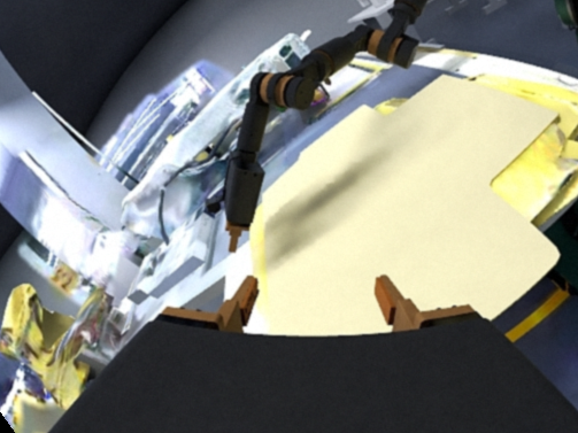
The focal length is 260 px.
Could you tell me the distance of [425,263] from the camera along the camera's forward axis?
25.6 cm

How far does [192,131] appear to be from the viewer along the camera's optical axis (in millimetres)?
806

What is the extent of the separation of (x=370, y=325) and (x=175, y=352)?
23.9cm

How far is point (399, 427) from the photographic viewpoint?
0.134ft

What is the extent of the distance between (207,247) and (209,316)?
2.388 feet

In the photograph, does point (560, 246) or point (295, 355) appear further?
point (560, 246)

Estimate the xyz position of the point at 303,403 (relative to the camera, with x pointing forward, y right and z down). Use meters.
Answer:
(0.052, 0.003, 0.046)

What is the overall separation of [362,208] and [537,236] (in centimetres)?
25.0

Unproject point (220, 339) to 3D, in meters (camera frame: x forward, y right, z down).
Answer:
(0.078, -0.023, 0.040)

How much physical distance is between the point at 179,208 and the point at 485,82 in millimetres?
1042

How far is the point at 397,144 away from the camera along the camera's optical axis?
414 mm

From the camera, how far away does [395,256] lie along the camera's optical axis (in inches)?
11.42

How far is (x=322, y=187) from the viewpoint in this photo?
0.491 metres

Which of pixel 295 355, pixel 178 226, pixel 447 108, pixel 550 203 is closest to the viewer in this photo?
pixel 295 355

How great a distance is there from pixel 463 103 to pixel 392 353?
17.86 inches

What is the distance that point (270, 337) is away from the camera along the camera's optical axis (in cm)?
7.9

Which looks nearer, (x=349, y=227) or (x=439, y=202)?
(x=439, y=202)

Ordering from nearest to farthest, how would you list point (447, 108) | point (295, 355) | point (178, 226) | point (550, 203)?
point (295, 355) → point (550, 203) → point (447, 108) → point (178, 226)

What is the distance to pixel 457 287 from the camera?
0.213 meters

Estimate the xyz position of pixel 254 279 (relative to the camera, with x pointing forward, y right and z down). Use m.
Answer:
(0.154, -0.021, 0.038)

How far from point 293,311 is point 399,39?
56.9cm

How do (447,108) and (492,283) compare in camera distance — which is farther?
(447,108)

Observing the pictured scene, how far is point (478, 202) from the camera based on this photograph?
244 mm
